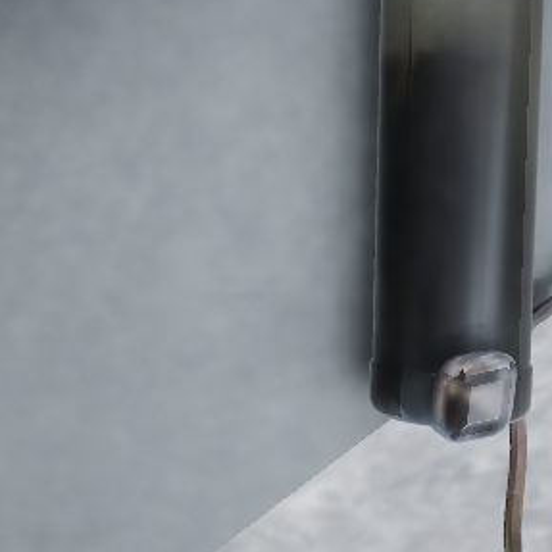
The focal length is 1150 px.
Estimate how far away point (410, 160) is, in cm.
27.0
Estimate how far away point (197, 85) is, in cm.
29.6
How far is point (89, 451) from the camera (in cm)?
30.9
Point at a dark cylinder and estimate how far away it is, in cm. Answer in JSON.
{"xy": [451, 337], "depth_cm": 27.1}
